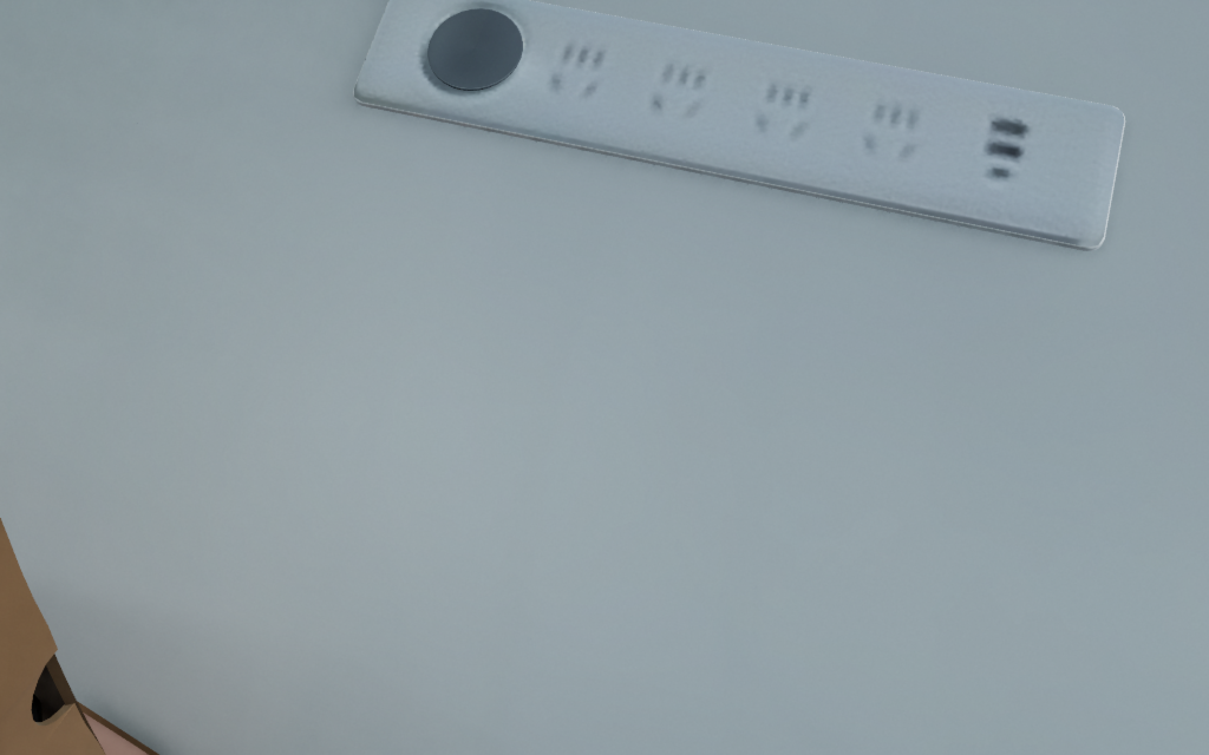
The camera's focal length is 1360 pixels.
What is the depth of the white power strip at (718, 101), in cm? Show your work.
Real size: about 29.5 cm
Edge pixels: (375, 33), (1114, 181)
Apparent size = sqrt((1114 - 375)^2 + (181 - 33)^2) = 754 px
Depth = focal length * real size / apparent size = 1360 * 29.5 / 754 = 53.2 cm
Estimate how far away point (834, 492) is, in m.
0.47
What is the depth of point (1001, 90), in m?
0.52
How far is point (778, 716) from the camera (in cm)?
44.5
